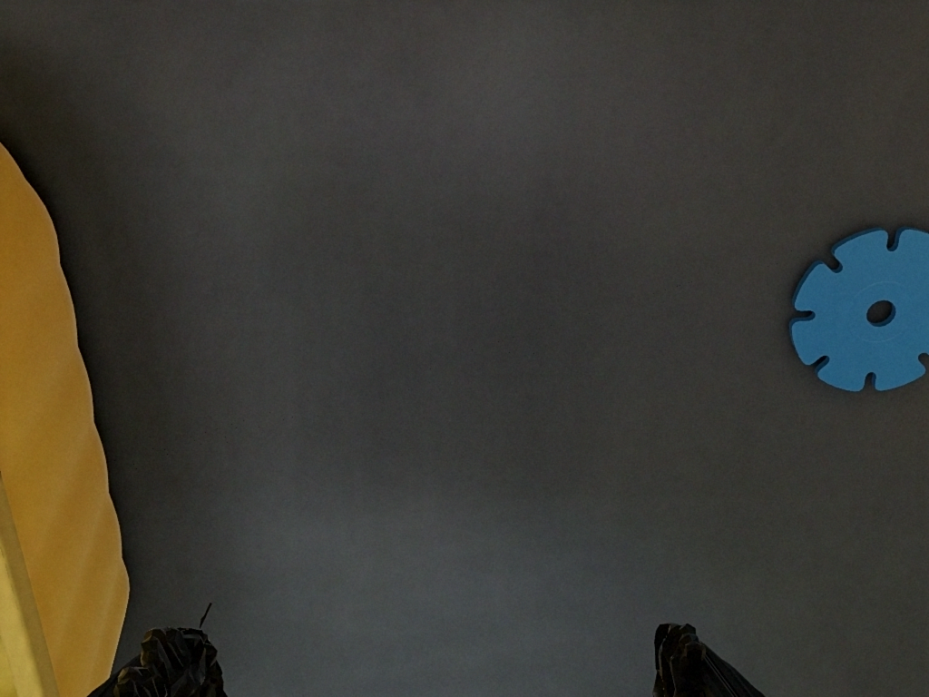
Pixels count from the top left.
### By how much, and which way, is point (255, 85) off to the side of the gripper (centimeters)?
3.2 centimeters to the left.

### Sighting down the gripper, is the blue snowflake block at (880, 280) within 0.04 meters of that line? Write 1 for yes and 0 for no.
0

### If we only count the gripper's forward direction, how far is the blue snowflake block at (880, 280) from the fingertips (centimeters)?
9.1 centimeters.

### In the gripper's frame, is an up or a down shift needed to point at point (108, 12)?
Up.

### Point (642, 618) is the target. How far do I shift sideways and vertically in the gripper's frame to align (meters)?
0.044 meters to the right and 0.076 meters down.

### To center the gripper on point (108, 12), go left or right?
Left.

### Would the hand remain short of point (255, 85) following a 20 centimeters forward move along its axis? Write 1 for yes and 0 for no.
0

